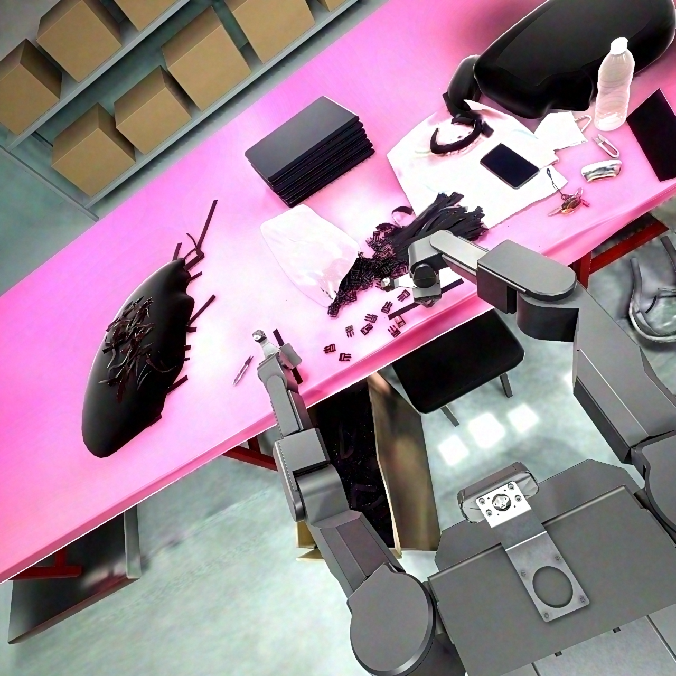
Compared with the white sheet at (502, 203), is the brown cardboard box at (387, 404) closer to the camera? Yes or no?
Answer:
no
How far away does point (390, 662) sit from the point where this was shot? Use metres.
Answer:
~0.49 m
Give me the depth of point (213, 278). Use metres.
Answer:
~1.52 m
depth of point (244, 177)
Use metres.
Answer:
~1.72 m
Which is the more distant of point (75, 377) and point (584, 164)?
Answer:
point (75, 377)
